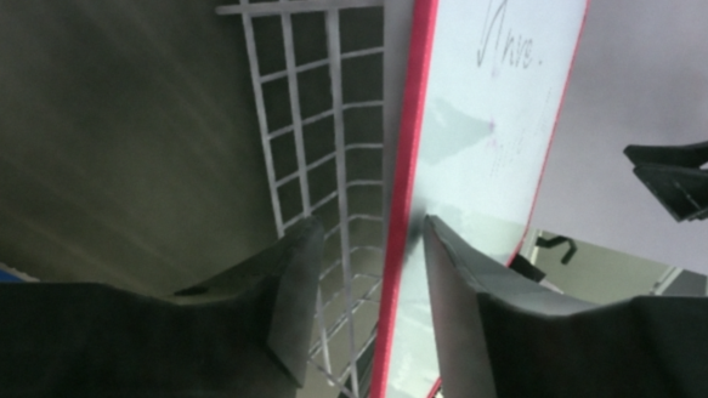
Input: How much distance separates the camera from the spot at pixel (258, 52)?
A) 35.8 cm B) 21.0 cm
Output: B
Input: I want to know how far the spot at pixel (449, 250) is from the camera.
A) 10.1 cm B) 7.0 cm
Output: A
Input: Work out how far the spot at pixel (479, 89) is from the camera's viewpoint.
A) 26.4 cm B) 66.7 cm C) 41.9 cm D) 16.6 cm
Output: D
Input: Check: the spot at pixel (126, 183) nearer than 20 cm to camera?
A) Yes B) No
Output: A
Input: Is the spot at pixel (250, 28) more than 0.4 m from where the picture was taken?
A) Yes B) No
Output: B
